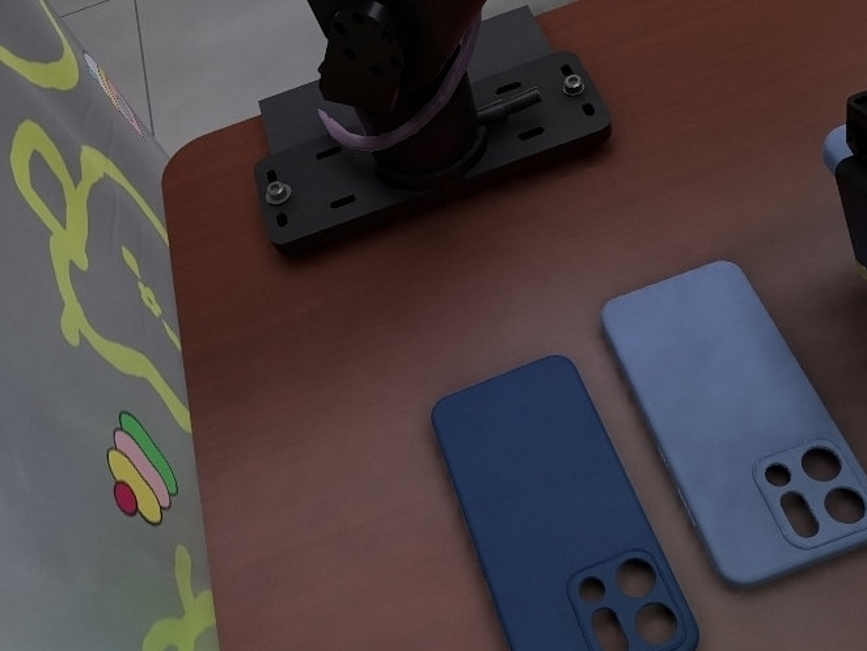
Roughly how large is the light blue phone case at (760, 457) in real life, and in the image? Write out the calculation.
Actual size ~ 14.8 cm
Edge pixels: (673, 276), (812, 564)
Size in pixels = sqrt((812 - 673)**2 + (564 - 276)**2) = 320 px
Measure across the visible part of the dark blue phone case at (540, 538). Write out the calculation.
Actual size ~ 7.3 cm
Edge pixels: (479, 563), (639, 499)
Size in pixels = sqrt((639 - 479)**2 + (563 - 499)**2) = 172 px
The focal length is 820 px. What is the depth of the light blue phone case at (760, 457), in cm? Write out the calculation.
Depth = focal length * actual size / size in pixels = 820 * 14.8 / 320 = 37.9 cm
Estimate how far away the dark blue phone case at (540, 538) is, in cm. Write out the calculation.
Depth = focal length * actual size / size in pixels = 820 * 7.3 / 172 = 34.8 cm
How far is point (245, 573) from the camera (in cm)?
37.5
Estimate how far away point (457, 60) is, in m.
0.389
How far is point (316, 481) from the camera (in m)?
0.392
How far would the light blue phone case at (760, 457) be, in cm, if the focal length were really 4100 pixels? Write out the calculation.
Depth = focal length * actual size / size in pixels = 4100 * 14.8 / 320 = 189.6 cm
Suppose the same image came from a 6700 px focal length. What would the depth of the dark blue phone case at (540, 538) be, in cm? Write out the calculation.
Depth = focal length * actual size / size in pixels = 6700 * 7.3 / 172 = 284.4 cm
